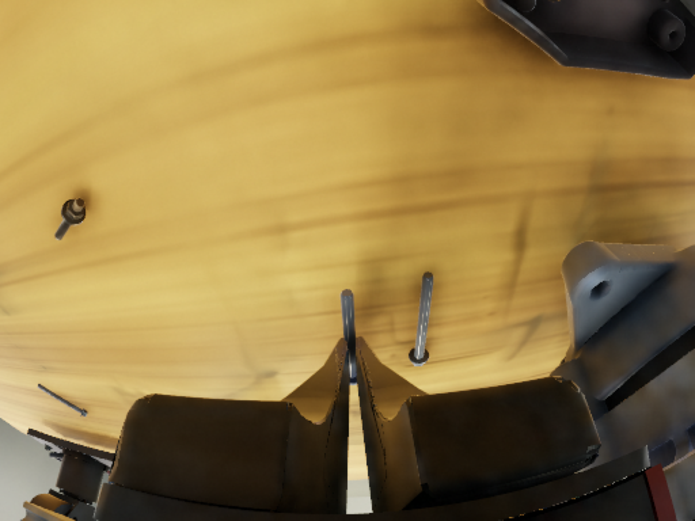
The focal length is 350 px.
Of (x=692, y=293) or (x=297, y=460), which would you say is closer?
(x=297, y=460)

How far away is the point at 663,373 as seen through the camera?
7.4 cm

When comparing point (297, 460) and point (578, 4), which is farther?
point (578, 4)

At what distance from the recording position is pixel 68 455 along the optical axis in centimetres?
29.7

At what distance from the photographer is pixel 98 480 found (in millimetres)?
307

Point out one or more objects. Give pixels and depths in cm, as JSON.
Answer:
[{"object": "short flanged screw", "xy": [68, 215], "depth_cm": 10.1}, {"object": "through bolt", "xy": [418, 352], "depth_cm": 16.2}]

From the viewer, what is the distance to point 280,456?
0.03m

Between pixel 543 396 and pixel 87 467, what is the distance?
1.676ft

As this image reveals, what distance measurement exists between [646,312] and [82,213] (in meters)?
0.21

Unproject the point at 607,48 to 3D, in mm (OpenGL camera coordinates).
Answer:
(74, 60, -66)

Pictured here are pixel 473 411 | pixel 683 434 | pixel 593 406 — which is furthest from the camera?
pixel 593 406

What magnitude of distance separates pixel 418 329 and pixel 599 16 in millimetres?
140

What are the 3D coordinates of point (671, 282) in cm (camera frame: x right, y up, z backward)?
(11.3, -0.8, -8.4)

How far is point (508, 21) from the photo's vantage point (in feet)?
0.19

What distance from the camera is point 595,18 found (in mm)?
64

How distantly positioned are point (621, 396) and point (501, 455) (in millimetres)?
107

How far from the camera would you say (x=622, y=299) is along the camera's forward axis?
0.312 feet

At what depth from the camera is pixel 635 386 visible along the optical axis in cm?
8.4
